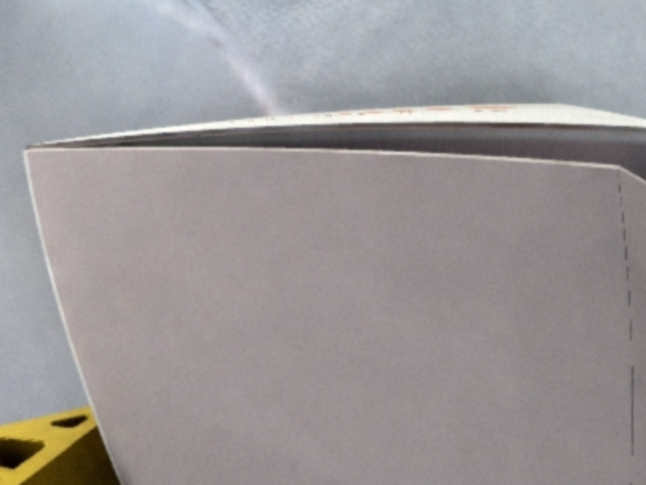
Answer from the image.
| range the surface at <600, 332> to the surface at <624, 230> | 0.2 in |
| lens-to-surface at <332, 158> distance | 1.4 in |
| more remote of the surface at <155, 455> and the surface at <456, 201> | the surface at <155, 455> |
